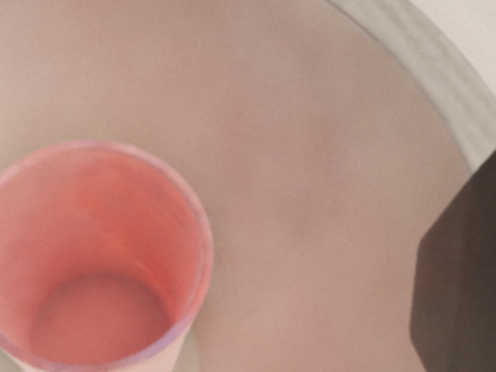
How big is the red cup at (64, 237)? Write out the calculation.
Actual size ~ 4.3 cm
Edge pixels: (0, 174), (178, 351)
Size in the image = sqrt((178 - 0)**2 + (351 - 174)**2) = 251 px
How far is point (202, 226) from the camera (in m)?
0.150
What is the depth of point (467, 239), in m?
0.078
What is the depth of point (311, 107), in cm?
18.3
